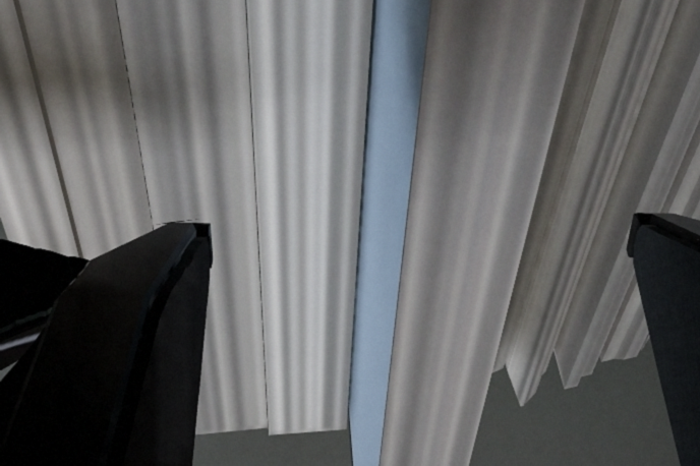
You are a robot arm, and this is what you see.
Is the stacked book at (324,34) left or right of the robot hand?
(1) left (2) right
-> (1) left
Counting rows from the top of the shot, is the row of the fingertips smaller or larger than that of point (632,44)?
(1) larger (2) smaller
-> (1) larger
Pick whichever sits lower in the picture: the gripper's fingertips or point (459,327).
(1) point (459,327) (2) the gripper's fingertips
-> (1) point (459,327)
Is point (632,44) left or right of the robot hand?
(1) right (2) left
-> (1) right
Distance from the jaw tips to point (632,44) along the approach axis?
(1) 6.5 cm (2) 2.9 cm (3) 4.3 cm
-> (1) 6.5 cm
